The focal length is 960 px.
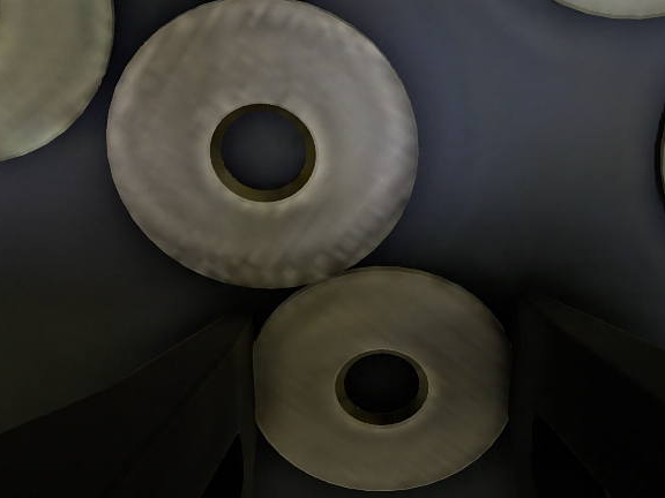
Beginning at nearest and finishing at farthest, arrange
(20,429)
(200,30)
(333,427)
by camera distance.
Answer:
(20,429) → (200,30) → (333,427)

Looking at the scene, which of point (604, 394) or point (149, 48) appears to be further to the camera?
point (149, 48)

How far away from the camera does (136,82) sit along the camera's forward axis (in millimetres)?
92

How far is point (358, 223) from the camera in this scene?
0.099 m

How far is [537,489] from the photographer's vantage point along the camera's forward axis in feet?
0.304

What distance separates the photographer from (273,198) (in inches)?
3.87

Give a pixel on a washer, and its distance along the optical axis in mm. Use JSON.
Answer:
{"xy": [442, 434], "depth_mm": 111}

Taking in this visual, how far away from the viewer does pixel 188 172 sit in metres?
0.097

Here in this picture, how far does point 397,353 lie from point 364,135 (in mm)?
26

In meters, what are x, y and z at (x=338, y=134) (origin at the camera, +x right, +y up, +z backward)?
(0.001, 0.011, -0.094)

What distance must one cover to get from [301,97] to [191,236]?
0.019 metres

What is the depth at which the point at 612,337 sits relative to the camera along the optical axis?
0.079 metres

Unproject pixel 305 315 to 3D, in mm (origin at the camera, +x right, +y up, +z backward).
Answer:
(-3, -7, -104)

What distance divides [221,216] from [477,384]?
0.034m

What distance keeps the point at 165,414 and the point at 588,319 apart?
0.133ft

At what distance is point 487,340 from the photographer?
0.105 m

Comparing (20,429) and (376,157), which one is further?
(376,157)

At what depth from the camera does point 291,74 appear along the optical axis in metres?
0.092
